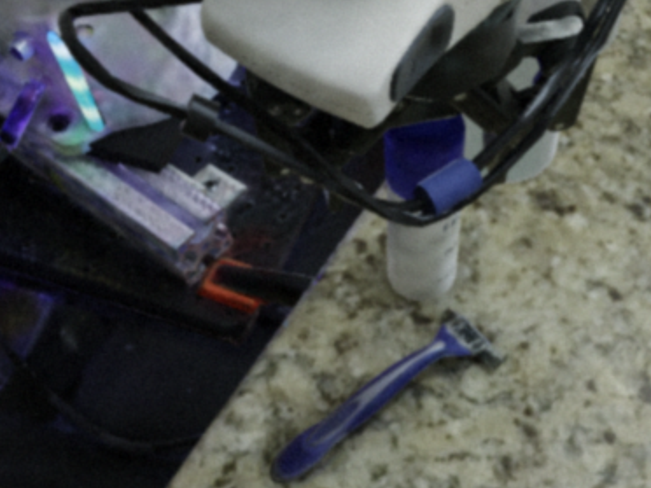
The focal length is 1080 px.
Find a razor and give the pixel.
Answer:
(455,327)

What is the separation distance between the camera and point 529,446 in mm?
510

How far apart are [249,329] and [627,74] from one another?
0.927 feet

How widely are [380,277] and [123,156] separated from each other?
0.22 m

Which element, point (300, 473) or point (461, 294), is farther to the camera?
point (461, 294)

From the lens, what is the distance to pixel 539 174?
0.60 metres

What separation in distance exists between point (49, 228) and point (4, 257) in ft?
0.12

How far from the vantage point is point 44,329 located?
0.71 m

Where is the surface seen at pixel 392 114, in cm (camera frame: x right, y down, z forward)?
(2.7, -5.2, 43.7)

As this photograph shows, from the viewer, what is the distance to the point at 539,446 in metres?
0.51

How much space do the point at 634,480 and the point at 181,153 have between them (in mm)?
407

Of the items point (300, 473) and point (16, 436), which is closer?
point (300, 473)

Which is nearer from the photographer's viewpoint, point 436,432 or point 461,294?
point 436,432

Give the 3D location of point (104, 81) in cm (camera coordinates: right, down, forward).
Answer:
(-6.5, -4.8, 32.7)

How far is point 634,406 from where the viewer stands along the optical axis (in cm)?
51.8

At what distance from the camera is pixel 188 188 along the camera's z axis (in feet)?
2.27

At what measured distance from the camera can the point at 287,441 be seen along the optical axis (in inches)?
20.53

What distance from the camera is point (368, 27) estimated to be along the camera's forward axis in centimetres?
31.5
